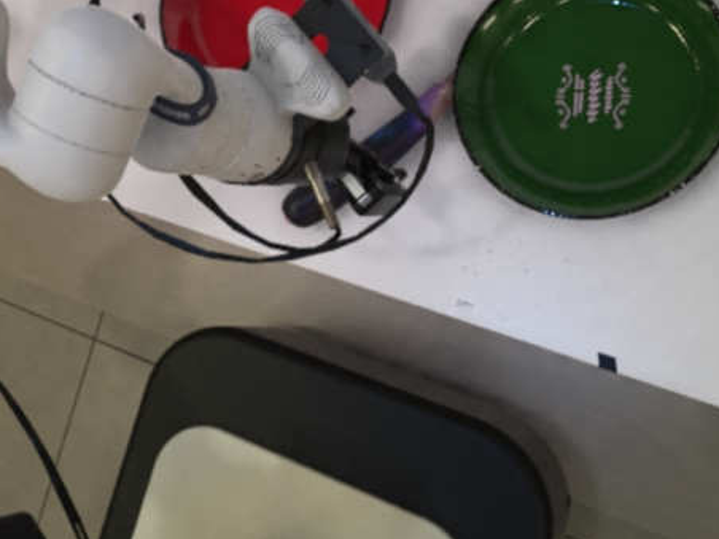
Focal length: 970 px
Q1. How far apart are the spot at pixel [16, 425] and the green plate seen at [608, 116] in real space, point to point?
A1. about 122.2 cm

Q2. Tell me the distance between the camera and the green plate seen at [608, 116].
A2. about 84.6 cm

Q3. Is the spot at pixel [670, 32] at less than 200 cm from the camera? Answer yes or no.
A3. yes

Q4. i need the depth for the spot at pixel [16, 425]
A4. about 166.3 cm

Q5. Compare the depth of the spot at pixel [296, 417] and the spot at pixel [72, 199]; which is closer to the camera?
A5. the spot at pixel [72, 199]

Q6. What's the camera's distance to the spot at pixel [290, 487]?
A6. about 123.0 cm

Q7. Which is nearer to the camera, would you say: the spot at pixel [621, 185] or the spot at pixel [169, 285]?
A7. the spot at pixel [621, 185]

